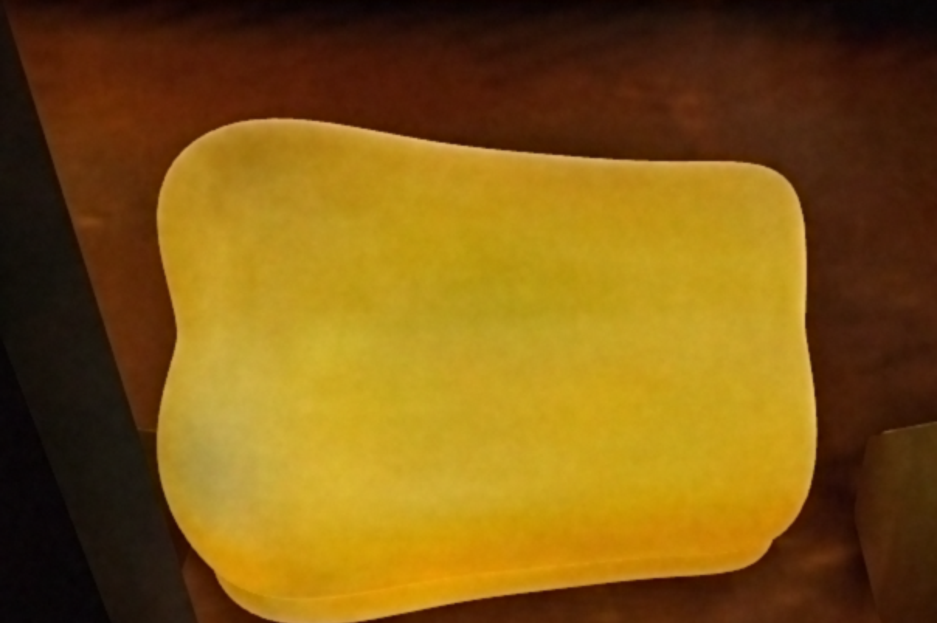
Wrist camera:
**Along the viewing direction, how far away is the yellow toy bell pepper at (x=329, y=341)?**
approx. 93 millimeters

**How wide do my fingers need to spread to hold the yellow toy bell pepper at (x=329, y=341)?**
approx. 52 millimeters

